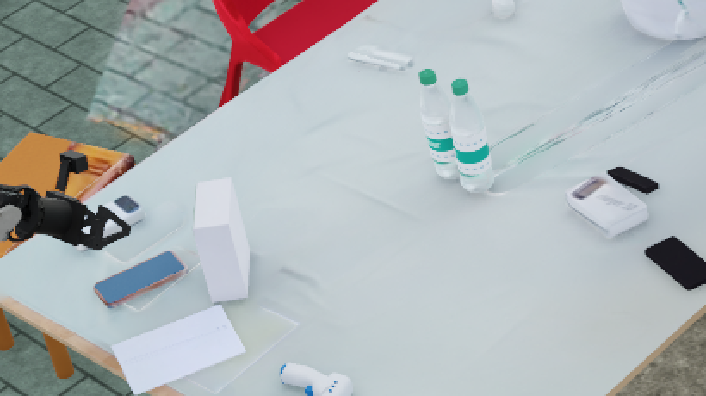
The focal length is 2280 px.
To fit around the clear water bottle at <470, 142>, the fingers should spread 6 centimeters.
